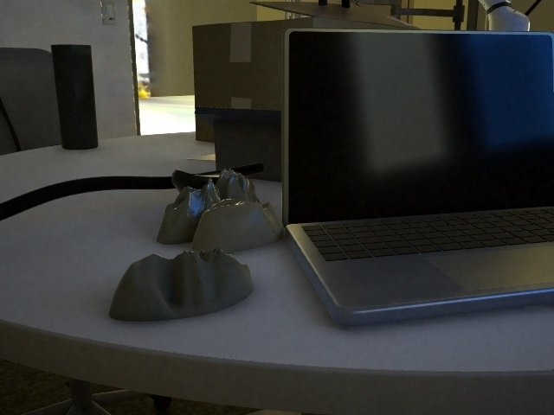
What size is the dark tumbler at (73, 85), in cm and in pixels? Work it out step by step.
Actual size ~ 21.6 cm
Edges: (71, 44), (78, 149)
Apparent size = sqrt((78 - 71)**2 + (149 - 44)**2) = 105 px
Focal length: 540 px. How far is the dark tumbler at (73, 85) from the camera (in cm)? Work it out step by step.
Depth = focal length * actual size / apparent size = 540 * 21.6 / 105 = 111.1 cm
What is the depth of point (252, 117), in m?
0.80
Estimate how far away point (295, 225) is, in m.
0.54
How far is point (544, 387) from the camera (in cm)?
30.3
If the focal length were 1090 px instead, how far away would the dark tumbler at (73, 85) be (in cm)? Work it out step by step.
Depth = focal length * actual size / apparent size = 1090 * 21.6 / 105 = 224.2 cm
